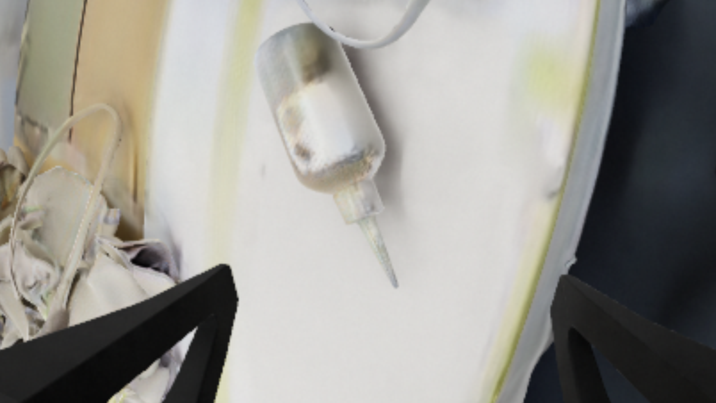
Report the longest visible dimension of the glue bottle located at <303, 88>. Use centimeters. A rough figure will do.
11 centimeters
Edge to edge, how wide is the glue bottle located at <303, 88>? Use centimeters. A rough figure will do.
6 centimeters
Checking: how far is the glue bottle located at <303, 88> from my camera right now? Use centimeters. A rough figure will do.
25 centimeters
